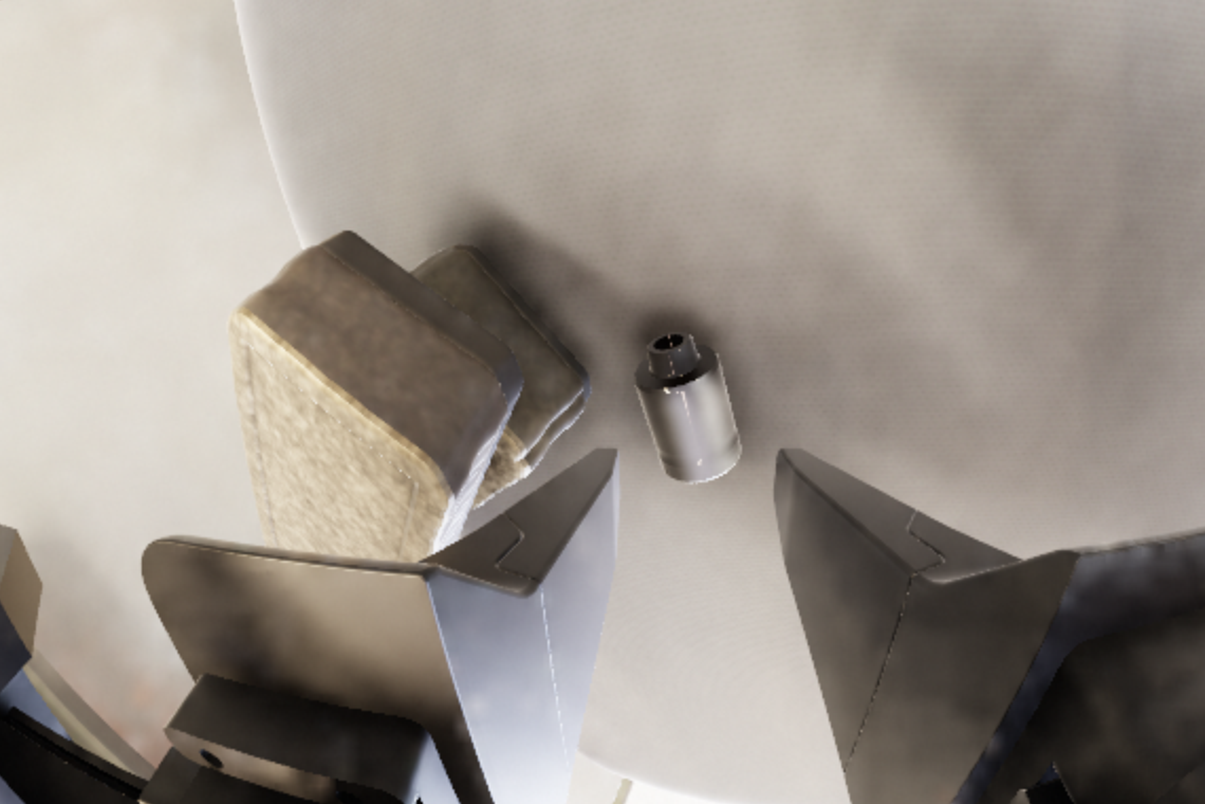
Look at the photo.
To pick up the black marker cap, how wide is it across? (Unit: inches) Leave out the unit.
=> 0.7
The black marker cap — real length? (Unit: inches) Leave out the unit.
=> 1.3
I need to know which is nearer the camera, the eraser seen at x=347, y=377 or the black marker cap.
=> eraser
